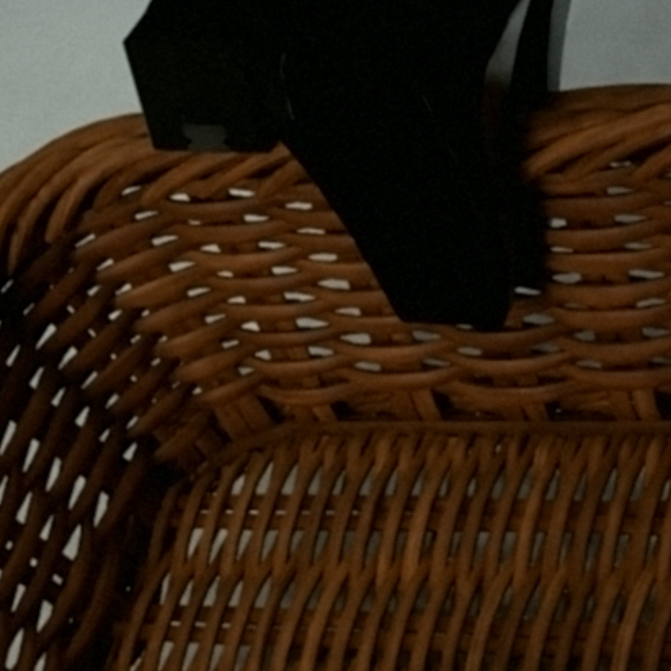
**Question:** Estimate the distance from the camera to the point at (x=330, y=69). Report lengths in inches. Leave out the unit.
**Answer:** 20.1

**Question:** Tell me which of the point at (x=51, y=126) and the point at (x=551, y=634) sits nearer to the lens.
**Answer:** point at (x=551, y=634)

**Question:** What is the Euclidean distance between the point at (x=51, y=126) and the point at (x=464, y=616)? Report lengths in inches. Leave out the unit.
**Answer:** 8.9

